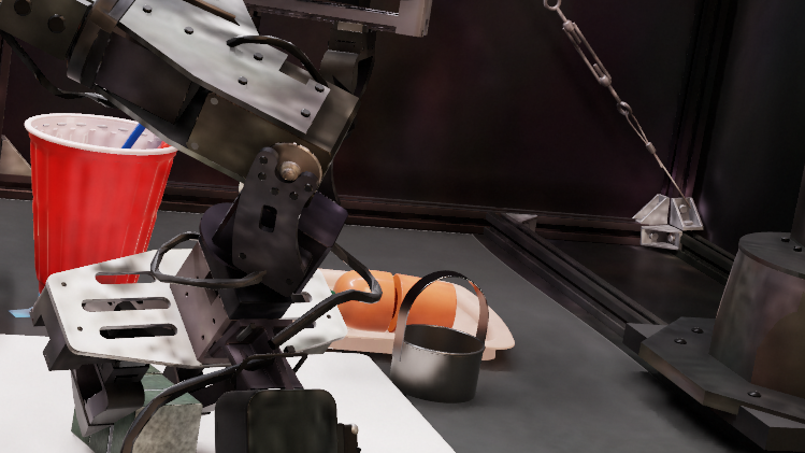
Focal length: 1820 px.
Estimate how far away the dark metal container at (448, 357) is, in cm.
107.5
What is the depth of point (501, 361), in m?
1.180
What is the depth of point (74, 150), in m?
1.082
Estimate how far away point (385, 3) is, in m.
1.481
